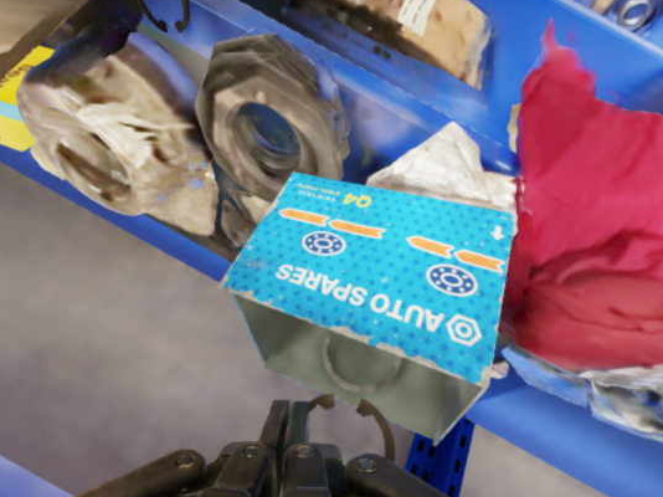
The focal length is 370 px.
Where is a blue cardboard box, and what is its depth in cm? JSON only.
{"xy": [400, 286], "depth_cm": 20.1}
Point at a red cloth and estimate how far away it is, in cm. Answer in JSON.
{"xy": [612, 245], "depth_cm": 23.9}
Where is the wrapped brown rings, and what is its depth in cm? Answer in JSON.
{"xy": [157, 163], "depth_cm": 29.3}
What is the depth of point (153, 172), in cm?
29.4
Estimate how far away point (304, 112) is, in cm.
23.5
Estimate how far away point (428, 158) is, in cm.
23.1
